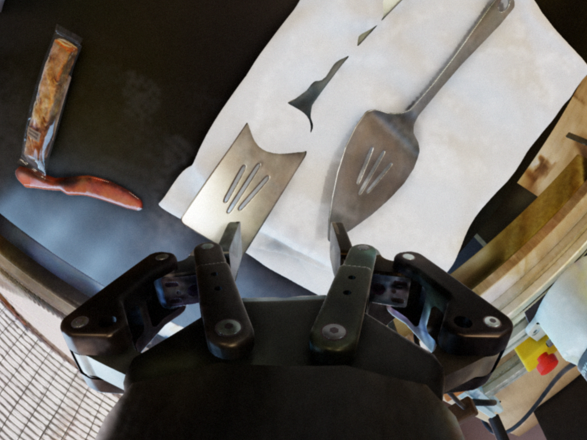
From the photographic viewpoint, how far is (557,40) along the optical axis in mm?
179

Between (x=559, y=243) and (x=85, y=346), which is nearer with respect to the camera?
(x=85, y=346)

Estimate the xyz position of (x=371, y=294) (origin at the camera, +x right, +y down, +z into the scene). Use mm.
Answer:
(32, 31, 121)

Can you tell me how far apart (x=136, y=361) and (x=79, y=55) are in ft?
0.915

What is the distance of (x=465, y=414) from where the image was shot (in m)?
0.367

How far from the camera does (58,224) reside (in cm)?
28.6

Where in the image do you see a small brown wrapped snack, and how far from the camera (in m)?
(53, 85), 0.196 m

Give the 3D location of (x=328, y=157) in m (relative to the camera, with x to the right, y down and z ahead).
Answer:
(0.028, -0.050, 0.242)

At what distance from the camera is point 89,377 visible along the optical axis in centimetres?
7.4

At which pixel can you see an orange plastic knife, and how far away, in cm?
[101, 185], 26.2 cm

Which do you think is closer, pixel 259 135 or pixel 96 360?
pixel 96 360

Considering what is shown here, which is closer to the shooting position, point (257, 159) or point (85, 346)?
point (85, 346)

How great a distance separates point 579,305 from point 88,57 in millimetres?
623

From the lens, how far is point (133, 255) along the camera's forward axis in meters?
0.306

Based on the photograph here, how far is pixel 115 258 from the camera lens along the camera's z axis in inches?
12.10

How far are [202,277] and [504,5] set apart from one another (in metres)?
0.314

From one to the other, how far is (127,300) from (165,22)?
0.730 ft

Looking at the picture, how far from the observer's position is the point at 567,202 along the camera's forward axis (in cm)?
31.8

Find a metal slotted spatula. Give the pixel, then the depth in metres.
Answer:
(392,129), 0.228 metres

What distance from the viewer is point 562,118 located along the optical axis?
943 millimetres
